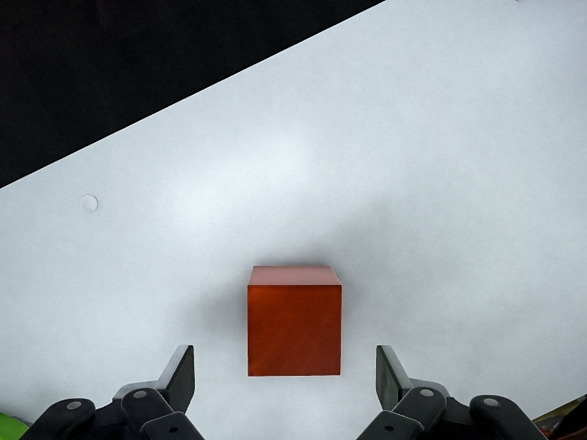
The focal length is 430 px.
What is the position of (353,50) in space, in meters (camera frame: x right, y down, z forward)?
(0.038, -0.106, 0.270)

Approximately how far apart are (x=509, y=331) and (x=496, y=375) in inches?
1.26

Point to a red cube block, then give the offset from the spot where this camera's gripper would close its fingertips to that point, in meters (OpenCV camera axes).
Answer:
(298,336), offset (0.006, 0.000, 0.039)

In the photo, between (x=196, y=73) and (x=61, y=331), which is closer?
(x=61, y=331)

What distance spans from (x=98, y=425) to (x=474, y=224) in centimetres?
24.2

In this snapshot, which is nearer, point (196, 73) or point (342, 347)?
point (342, 347)

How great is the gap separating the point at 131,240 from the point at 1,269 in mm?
84

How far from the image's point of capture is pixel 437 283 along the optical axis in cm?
28.6

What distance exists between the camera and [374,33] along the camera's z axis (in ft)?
0.883

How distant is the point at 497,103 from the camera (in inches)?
10.87

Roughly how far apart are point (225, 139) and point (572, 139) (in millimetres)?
224

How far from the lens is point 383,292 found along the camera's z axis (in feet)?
0.935

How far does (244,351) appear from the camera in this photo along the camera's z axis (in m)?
0.284

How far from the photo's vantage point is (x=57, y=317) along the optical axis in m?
0.277

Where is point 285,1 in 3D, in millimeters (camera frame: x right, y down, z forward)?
(-21, -576, 1137)

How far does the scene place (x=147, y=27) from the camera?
113.0cm

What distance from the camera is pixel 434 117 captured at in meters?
0.275
